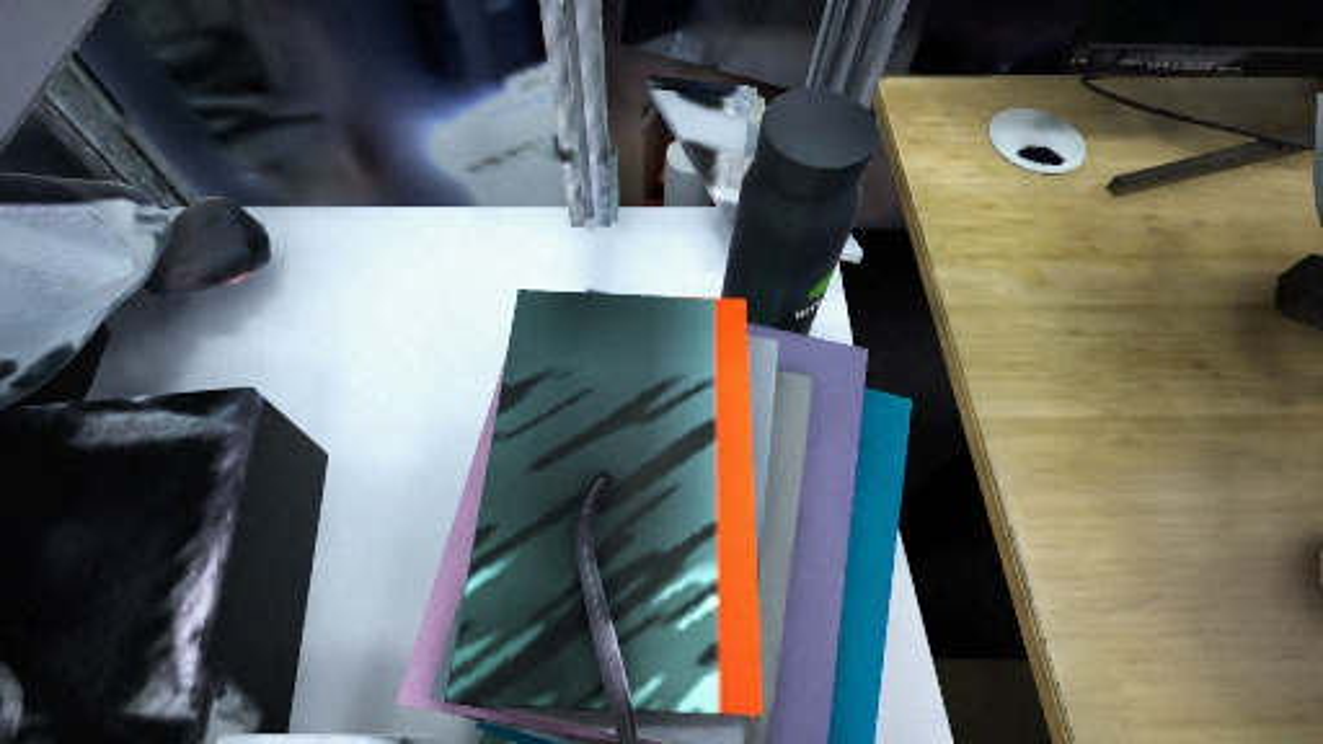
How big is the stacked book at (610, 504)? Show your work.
Physical span ≈ 22.1 cm
Opposite edges: (603, 709), (619, 294)
Span in the image = √((619 - 603)² + (709 - 294)²) = 415 px
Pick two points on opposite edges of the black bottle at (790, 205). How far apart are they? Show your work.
Physical span ≈ 7.4 cm
Opposite edges: (739, 190), (852, 225)
Span in the image = √((852 - 739)² + (225 - 190)²) = 118 px
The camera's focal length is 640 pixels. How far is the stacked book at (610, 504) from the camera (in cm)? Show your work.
Distance = focal length × physical span / span in the image = 640 × 22.1 / 415 = 34.1 cm
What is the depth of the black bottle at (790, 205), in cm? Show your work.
Distance = focal length × physical span / span in the image = 640 × 7.4 / 118 = 40.1 cm
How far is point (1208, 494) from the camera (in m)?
0.451
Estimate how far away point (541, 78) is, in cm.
82.6
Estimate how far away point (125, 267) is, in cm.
45.6
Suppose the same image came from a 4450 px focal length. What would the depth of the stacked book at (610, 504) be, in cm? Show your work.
Distance = focal length × physical span / span in the image = 4450 × 22.1 / 415 = 237.0 cm
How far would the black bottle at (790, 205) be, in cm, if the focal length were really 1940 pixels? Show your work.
Distance = focal length × physical span / span in the image = 1940 × 7.4 / 118 = 121.7 cm
